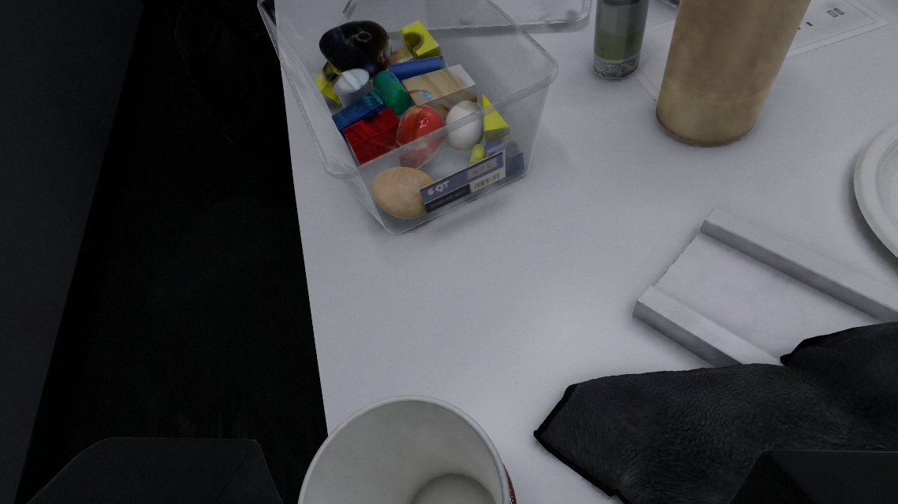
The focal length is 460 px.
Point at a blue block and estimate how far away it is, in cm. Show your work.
Pixel: (343, 120)
Edge pixels: (339, 132), (383, 104)
Size in pixels = sqrt((383 - 339)^2 + (132 - 104)^2) = 52 px
True size ≈ 5.6 cm
Depth = focal length * true size / size in pixels = 460 * 5.6 / 52 = 49.5 cm
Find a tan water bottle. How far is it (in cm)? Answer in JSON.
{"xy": [705, 89], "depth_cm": 38.9}
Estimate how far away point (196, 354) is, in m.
1.36
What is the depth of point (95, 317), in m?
1.51
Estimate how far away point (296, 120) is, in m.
0.58
